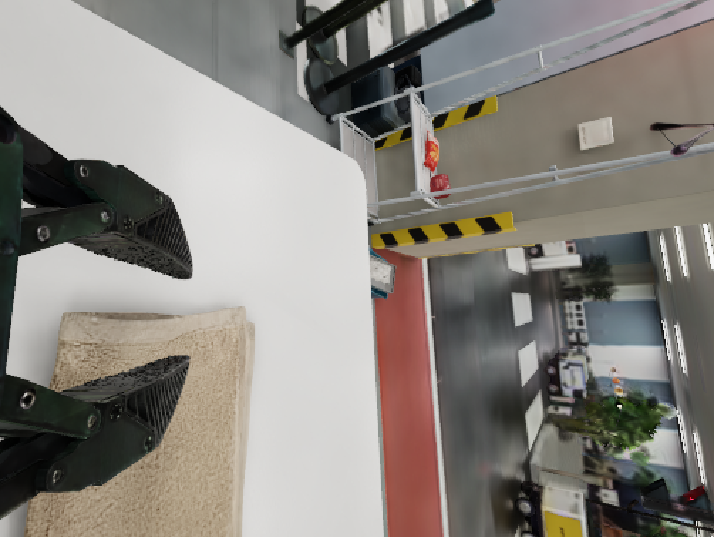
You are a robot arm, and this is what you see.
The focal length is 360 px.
whats the distance to pixel <71, 146> from the gripper fingers
Report lengths in centimeters. Answer in JSON. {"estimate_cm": 16.1}
Measure the sideways offset of pixel <295, 252> from the jaws. Report lengths in centimeters. Answer in JSON. Positive means right. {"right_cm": 2.7}
is pixel <135, 477> more right than the gripper fingers
Answer in JSON. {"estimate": false}
